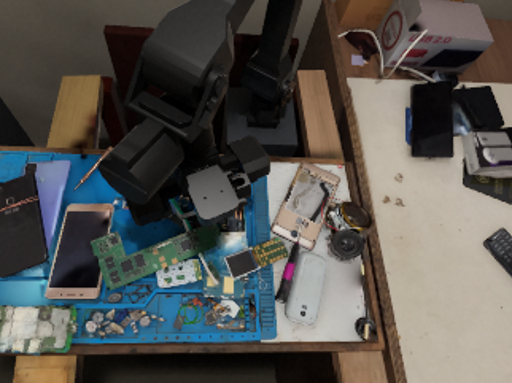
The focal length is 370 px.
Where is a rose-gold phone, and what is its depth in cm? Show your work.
Position in the image: (85, 224)
Endpoints: (71, 300), (86, 203)
Size in the image = sqrt((86 - 71)**2 + (300 - 203)**2) = 98 px
True size ~ 15.3 cm
Distance from the camera = focal length * true size / size in the image = 370 * 15.3 / 98 = 57.8 cm
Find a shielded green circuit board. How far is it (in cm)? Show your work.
Position in the image: (31, 326)
Endpoints: (26, 307), (26, 354)
Size in the image = 354 - 307 = 47 px
True size ~ 6.2 cm
Distance from the camera = focal length * true size / size in the image = 370 * 6.2 / 47 = 48.8 cm
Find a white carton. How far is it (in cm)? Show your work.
Position in the image: (466, 30)
Endpoints: (384, 15), (478, 56)
Size in the image = sqrt((478 - 384)**2 + (56 - 15)**2) = 103 px
True size ~ 21.5 cm
Distance from the camera = focal length * true size / size in the image = 370 * 21.5 / 103 = 77.2 cm
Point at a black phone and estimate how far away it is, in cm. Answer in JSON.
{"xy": [18, 256], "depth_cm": 54.9}
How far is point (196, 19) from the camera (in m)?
0.319
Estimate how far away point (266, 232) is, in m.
0.625
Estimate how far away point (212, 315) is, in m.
0.553
